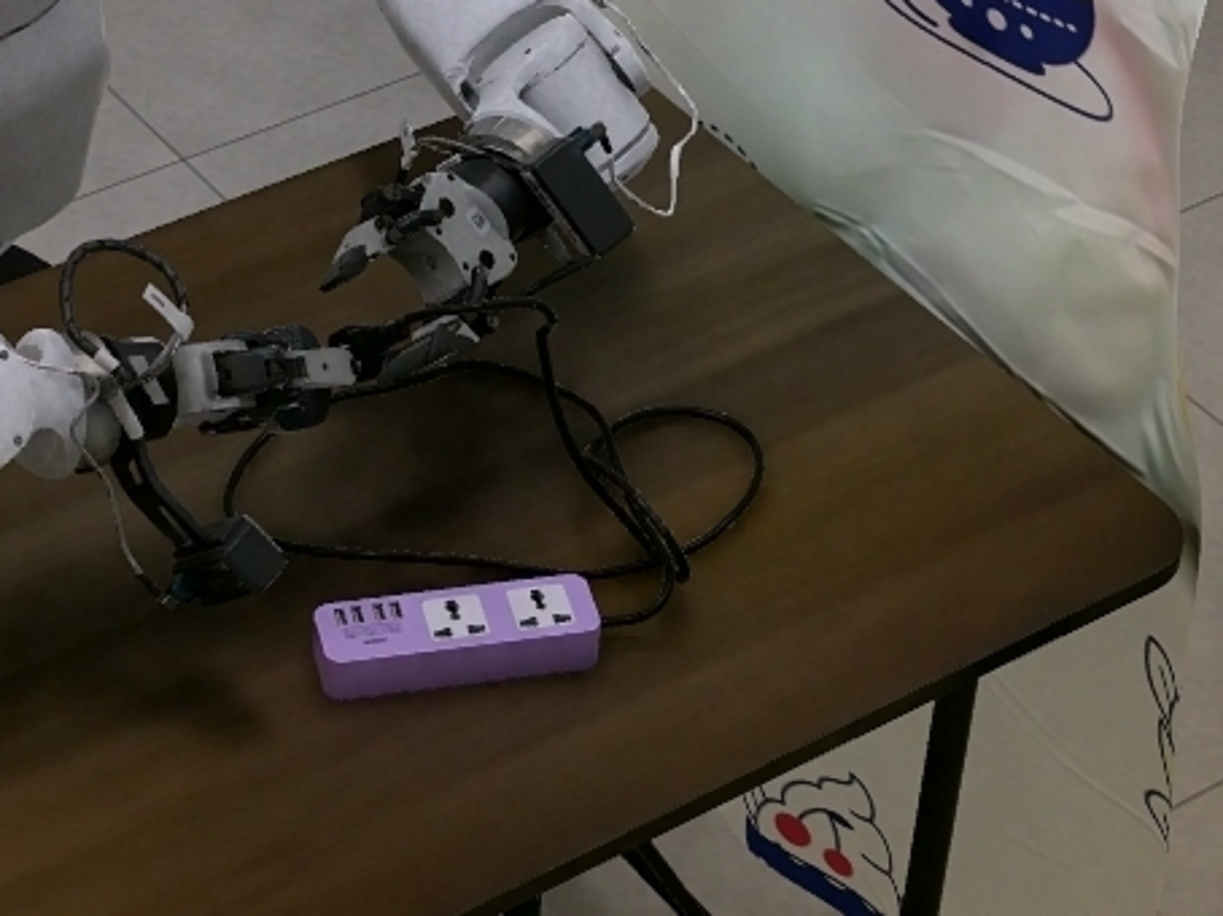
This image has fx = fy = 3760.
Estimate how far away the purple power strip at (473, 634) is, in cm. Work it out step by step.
Physical size ~ 16.4 cm
Endpoints: (315, 655), (600, 619)
Size in the image = sqrt((600 - 315)**2 + (655 - 619)**2) = 287 px
Depth = focal length * physical size / size in the image = 3760 * 16.4 / 287 = 214.9 cm
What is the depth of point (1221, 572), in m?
3.32
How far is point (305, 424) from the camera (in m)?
2.12
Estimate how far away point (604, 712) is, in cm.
211.7
